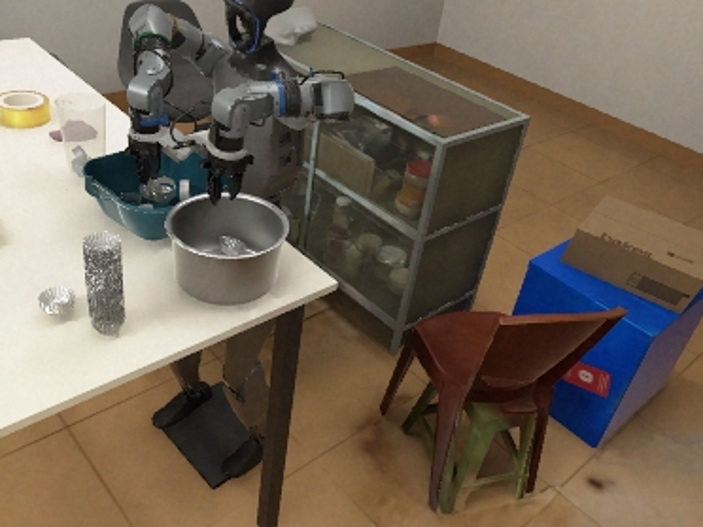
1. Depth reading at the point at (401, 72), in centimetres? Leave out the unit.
228
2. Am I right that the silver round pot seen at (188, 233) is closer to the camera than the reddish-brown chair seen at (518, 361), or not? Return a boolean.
True
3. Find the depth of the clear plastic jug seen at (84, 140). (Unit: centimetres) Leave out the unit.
136
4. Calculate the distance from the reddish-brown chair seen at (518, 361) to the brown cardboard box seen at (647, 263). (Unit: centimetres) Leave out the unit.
60
